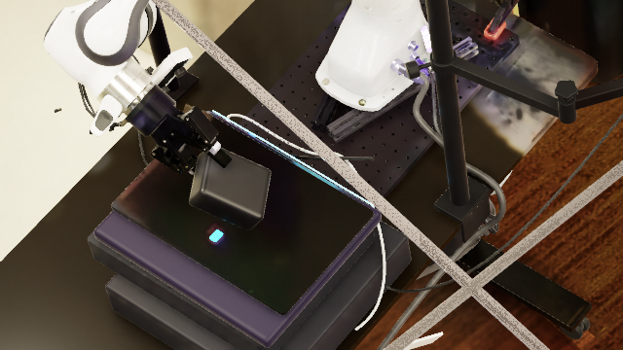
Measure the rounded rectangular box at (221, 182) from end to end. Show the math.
Physical size ≈ 12.3 cm
Edges: (194, 171), (265, 202)
Size in the image = √((265 − 194)² + (202 − 171)²) = 77 px
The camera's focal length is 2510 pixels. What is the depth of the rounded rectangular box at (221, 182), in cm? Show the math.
Distance from the camera = focal length × physical size / size in the image = 2510 × 12.3 / 77 = 400.9 cm
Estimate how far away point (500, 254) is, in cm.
504.2
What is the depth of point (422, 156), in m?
4.316
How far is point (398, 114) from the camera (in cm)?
435.7
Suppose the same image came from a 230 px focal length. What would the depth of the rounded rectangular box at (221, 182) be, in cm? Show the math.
Distance from the camera = focal length × physical size / size in the image = 230 × 12.3 / 77 = 36.7 cm
